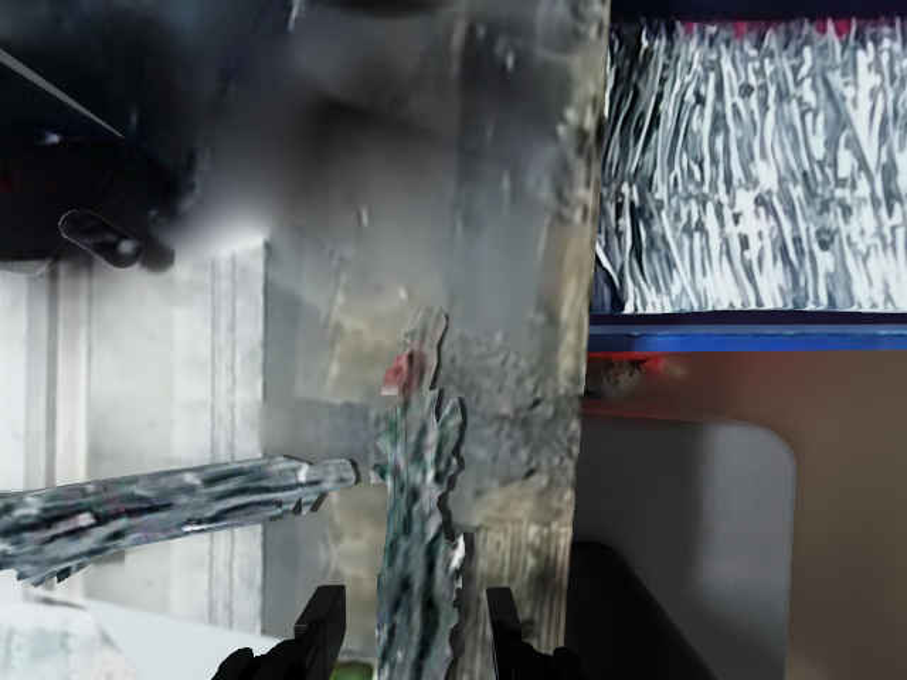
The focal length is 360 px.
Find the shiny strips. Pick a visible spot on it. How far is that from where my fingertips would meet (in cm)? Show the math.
Where the fingertips would meet: at (415, 610), depth ≈ 11.6 cm
Shiny strips: at (635, 189), depth ≈ 25.4 cm
Ahead = object depth − fingertip depth = 25.4 − 11.6 = 13.8 cm
Right of the fingertips ≈ 14.2 cm
Down from the fingertips ≈ -19.6 cm
Distance = √(ahead² + right² + down²) = √(13.8² + 14.2² + (-19.6)²) = 27.9 cm
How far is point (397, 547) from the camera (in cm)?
13.1
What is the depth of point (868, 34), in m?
0.268
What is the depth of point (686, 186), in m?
0.260
